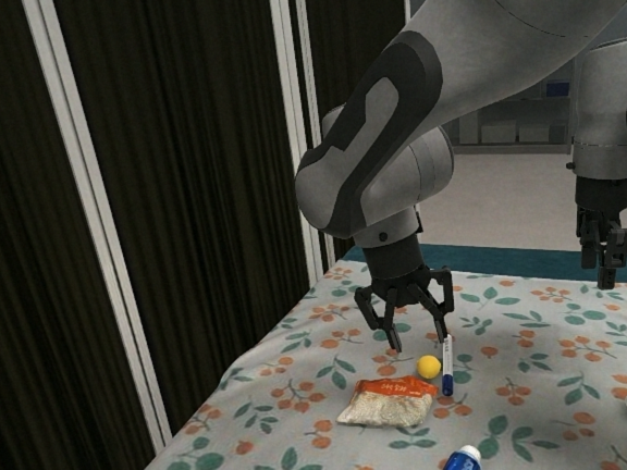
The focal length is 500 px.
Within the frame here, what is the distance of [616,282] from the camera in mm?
925

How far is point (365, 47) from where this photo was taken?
1816mm

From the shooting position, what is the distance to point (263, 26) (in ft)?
3.853

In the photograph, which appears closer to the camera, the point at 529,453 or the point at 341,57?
the point at 529,453

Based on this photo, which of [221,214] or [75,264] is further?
[221,214]

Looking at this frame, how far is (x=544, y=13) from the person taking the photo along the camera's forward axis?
0.290m

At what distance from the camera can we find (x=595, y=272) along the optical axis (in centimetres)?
97.7

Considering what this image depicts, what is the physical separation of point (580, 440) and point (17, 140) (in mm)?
930

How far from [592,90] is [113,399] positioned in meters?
1.016

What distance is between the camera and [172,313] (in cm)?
114.3

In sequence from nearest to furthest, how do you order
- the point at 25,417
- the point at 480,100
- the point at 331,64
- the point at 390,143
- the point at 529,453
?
the point at 480,100 < the point at 390,143 < the point at 529,453 < the point at 25,417 < the point at 331,64

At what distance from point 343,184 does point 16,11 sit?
0.700 metres

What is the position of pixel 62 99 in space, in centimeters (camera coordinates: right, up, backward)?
(-43.6, 23.6, -90.5)

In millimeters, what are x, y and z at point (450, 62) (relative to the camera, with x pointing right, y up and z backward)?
(94, 119, -339)

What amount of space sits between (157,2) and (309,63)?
735 millimetres

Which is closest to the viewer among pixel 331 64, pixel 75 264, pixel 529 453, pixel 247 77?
pixel 529 453

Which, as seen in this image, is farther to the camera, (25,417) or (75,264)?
(75,264)

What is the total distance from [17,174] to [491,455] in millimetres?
817

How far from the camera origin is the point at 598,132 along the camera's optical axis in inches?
25.21

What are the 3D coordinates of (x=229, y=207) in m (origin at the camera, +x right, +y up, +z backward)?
(-0.197, 0.066, -1.196)

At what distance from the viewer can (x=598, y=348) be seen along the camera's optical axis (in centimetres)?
74.6

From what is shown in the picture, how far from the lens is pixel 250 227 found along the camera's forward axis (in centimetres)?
125.0

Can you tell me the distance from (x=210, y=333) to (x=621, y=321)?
87.2 cm
